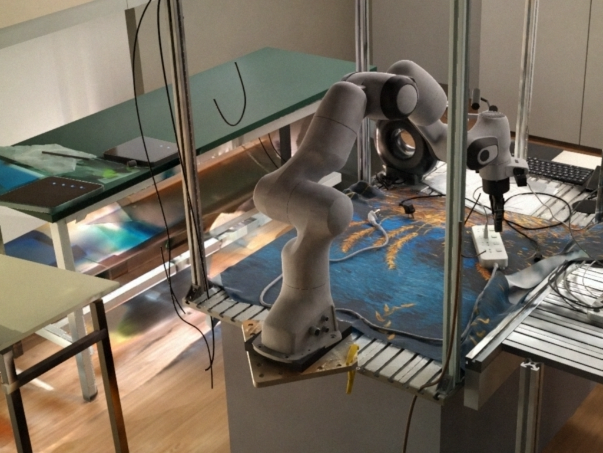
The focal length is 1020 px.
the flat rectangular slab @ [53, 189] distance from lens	3.3 m
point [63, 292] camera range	2.9 m
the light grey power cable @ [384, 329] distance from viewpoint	2.5 m
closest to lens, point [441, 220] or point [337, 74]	point [441, 220]
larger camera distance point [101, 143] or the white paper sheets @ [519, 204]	point [101, 143]
